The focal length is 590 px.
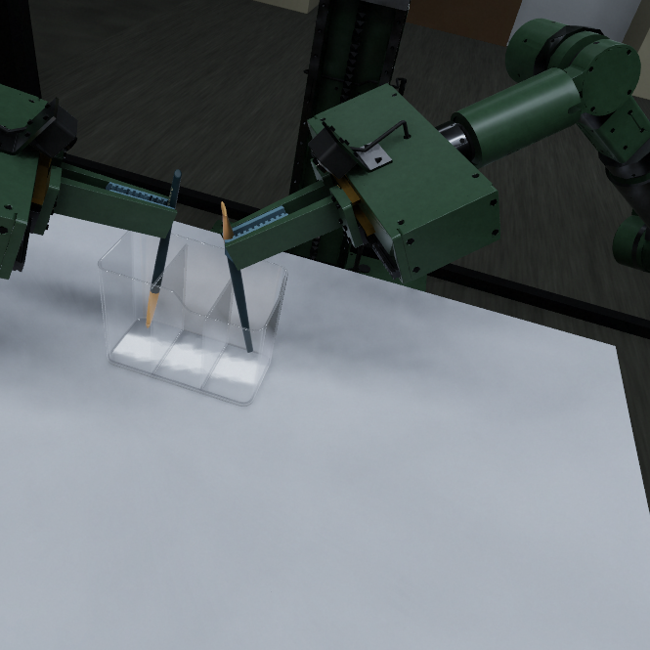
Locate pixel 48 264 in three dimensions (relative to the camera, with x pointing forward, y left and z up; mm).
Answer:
(554, 259, 58)

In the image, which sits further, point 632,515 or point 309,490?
point 632,515

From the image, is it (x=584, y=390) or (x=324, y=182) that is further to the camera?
(x=584, y=390)

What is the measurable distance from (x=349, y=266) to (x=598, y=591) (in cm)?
96.3

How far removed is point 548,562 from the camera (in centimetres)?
42.7

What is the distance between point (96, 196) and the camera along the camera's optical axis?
38.1 cm

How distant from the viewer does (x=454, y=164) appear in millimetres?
366

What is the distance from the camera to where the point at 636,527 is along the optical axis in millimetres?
460

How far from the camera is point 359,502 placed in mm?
434

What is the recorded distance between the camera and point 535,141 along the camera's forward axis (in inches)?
16.00

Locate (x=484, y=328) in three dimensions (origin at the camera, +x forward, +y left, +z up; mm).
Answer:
(594, -159, -3)

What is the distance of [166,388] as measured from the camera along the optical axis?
476mm

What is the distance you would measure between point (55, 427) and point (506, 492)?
0.334m

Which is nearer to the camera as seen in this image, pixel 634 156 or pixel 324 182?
pixel 324 182

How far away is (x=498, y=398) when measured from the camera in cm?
53.0

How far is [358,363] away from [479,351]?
0.405 feet

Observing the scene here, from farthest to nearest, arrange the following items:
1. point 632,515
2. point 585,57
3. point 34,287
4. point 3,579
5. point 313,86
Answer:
point 313,86, point 34,287, point 632,515, point 585,57, point 3,579

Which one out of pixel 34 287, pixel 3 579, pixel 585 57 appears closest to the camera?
pixel 3 579

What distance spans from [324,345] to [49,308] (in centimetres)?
24.1

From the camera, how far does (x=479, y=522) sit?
44.0 centimetres

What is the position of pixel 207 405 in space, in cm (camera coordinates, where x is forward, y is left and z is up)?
(47.1, 9.1, -6.1)

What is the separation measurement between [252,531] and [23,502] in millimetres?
147

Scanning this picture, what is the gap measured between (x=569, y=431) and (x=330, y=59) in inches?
28.82
